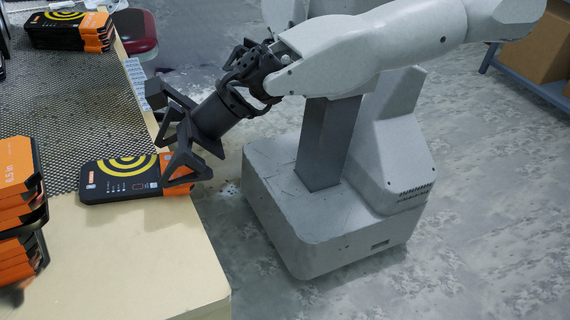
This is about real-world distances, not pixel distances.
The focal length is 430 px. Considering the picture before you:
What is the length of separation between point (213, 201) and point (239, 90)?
816 millimetres

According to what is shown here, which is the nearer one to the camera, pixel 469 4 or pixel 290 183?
pixel 469 4

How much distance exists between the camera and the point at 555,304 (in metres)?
1.477

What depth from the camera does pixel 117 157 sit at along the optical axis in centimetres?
71.3

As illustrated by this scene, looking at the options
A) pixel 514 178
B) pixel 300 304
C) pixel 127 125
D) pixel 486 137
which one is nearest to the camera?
pixel 127 125

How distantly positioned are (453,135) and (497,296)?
937 millimetres

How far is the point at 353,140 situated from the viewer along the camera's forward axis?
140.2cm

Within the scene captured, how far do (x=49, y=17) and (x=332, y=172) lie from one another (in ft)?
2.875

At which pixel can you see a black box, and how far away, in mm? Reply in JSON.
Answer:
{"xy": [132, 178], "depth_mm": 662}

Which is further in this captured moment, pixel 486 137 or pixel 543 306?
pixel 486 137

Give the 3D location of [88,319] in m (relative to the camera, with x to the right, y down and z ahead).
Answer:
(-0.230, 0.187, 0.502)

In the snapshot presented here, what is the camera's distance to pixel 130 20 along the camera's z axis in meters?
1.688

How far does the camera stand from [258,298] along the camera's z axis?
4.494 feet

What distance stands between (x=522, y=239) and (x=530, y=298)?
10.86 inches

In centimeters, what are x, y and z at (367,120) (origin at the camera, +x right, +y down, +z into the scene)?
(26.1, -12.5, 136.1)

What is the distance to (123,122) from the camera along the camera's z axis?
784 mm

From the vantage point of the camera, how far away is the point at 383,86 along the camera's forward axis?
1316 millimetres

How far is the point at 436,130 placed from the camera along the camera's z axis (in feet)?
7.206
